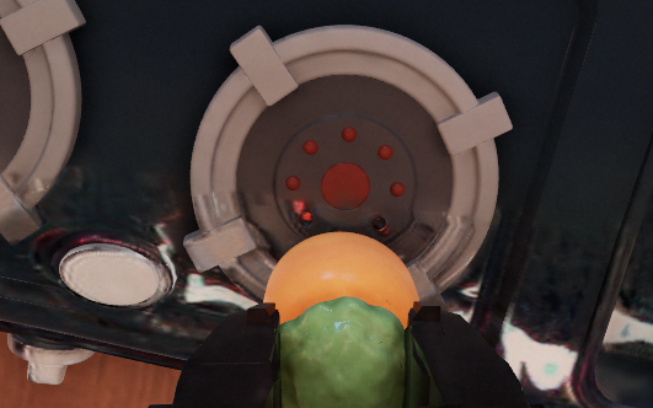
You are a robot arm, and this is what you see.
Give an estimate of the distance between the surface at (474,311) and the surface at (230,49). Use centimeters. 9.8 centimetres
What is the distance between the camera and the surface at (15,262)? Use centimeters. 23.8 centimetres
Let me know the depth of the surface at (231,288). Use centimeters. 24.1 centimetres
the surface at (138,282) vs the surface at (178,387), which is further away the surface at (138,282)
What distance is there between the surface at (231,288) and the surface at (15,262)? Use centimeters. 5.9 centimetres
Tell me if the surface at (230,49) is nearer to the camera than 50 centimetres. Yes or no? yes
